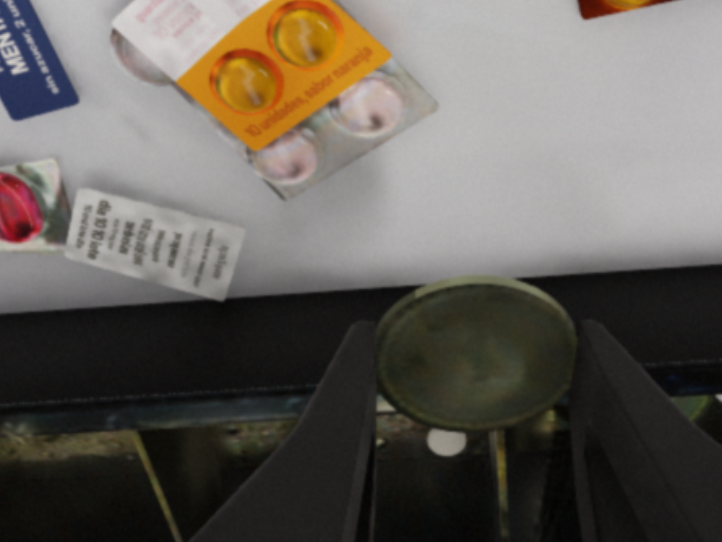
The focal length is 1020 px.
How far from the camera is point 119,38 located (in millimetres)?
172

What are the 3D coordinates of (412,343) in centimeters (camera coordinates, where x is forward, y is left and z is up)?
(14.5, -0.7, -1.0)

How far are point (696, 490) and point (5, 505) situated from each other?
19.9cm

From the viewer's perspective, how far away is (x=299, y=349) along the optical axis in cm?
20.1

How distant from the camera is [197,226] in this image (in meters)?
0.200

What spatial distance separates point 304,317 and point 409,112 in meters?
0.050

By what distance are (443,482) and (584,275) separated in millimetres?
67

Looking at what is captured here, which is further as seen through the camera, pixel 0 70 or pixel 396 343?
pixel 0 70

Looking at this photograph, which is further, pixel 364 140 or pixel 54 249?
pixel 54 249

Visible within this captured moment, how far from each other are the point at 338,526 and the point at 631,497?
0.038 m

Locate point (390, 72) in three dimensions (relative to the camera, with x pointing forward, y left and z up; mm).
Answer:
(177, -5, 34)

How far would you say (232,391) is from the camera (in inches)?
7.34

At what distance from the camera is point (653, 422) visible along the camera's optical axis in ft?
0.374

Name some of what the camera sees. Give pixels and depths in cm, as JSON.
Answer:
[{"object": "blue pill pack", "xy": [13, 55], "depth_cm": 17.7}, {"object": "large dark coin", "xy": [430, 361], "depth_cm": 14.7}, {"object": "red pill blister", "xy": [17, 200], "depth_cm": 19.3}, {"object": "silver-gray pill pack", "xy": [153, 242], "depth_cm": 20.3}]

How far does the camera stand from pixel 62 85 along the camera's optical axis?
18.1cm

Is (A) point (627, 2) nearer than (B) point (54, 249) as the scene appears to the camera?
Yes

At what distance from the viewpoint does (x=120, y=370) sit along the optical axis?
0.665 feet

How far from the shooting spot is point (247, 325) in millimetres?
208
